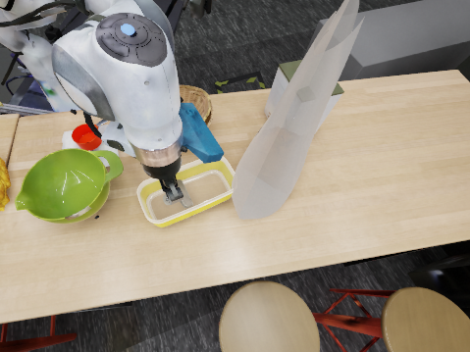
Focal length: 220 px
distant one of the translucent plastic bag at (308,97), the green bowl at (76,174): the green bowl
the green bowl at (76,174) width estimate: 19.4 centimetres
